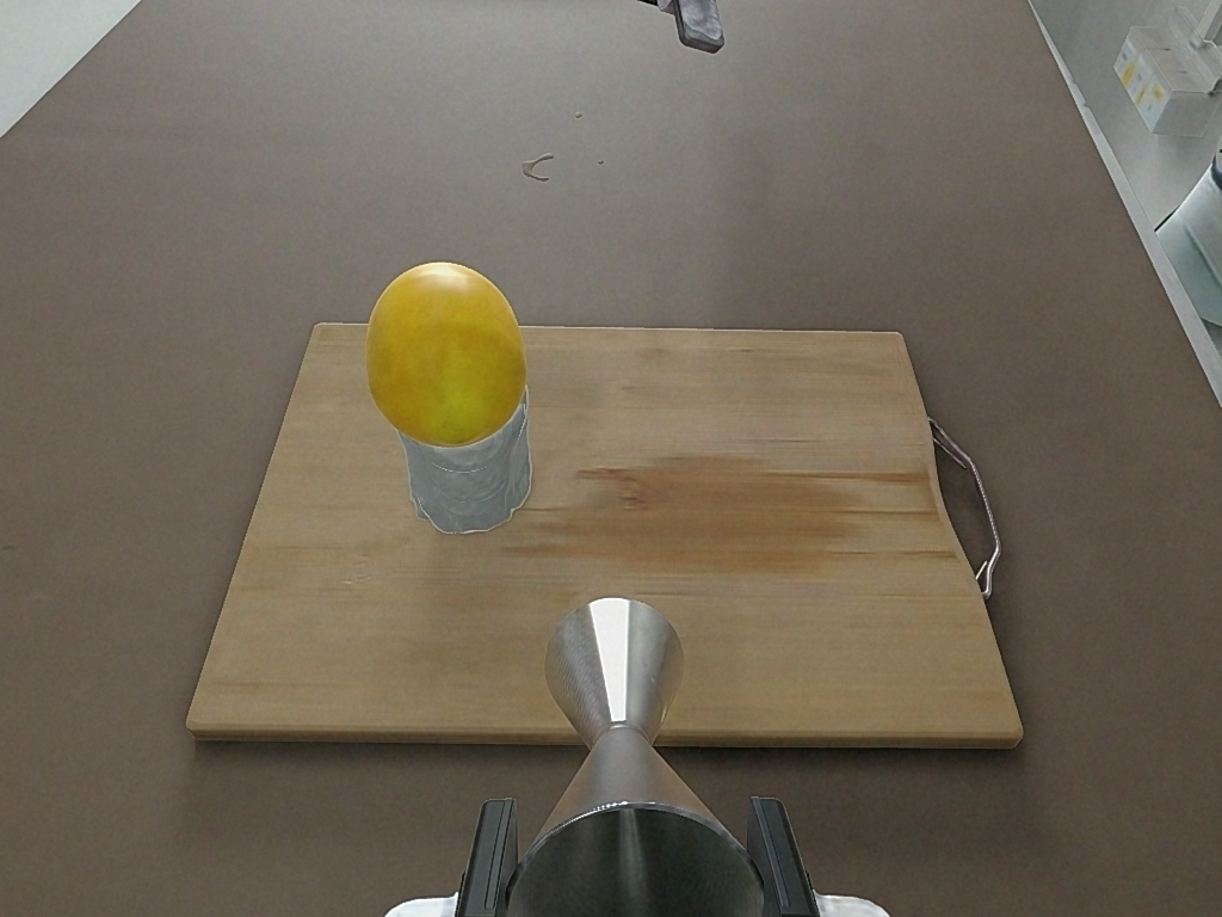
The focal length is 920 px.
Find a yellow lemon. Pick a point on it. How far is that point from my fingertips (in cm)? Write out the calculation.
Where the fingertips would meet: pixel (632, 838), depth ≈ 18.3 cm
Yellow lemon: pixel (448, 320), depth ≈ 34.4 cm
Forward = object depth − fingertip depth = 34.4 − 18.3 = 16.1 cm
Right of the fingertips ≈ -6.5 cm
Down from the fingertips ≈ -12.8 cm
Straight-line distance = √(forward² + right² + down²) = √(16.1² + (-6.5)² + (-12.8)²) = 21.6 cm
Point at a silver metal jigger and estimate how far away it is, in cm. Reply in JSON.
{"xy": [623, 814], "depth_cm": 21.2}
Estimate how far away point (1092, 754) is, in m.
0.369
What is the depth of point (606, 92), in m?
0.718
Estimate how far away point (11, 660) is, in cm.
38.8
